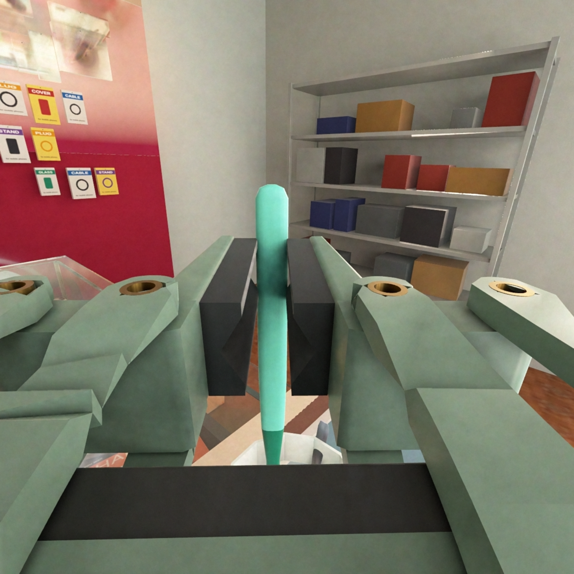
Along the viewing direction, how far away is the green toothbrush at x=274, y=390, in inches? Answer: 4.8 inches
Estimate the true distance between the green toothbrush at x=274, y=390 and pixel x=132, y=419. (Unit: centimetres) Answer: 7.8 centimetres
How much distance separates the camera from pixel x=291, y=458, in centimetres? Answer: 16.6 centimetres
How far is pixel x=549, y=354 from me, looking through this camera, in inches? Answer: 1.4 inches
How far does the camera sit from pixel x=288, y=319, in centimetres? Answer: 8.8 centimetres
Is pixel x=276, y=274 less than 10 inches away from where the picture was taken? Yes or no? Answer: yes
